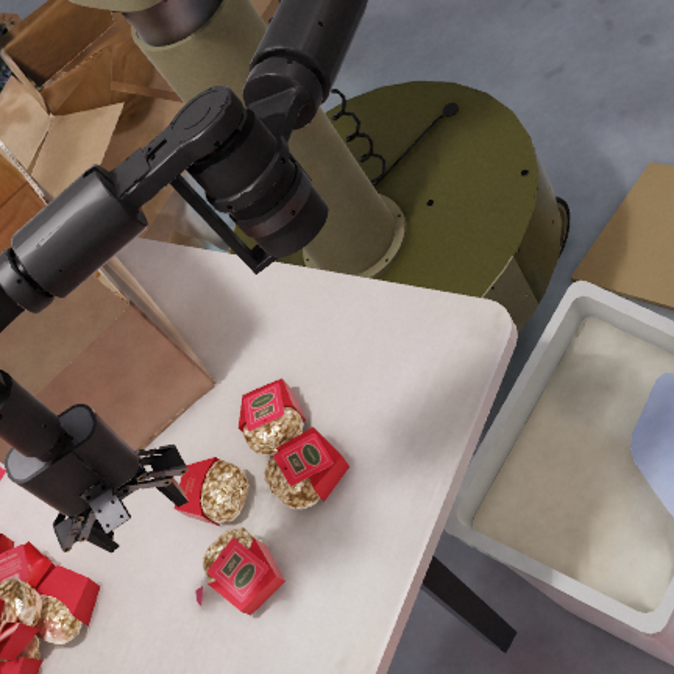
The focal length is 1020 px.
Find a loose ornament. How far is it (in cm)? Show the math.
Position in the image: (60, 617)
Edges: (51, 642), (74, 571)
Apparent size = sqrt((74 - 51)**2 + (642 - 571)**2) = 75 px
Real size ~ 8.9 cm
Distance from the camera = focal length * real size / apparent size = 1020 * 8.9 / 75 = 121.0 cm
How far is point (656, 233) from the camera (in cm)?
188.9
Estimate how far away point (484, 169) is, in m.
1.74
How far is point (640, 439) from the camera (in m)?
1.26
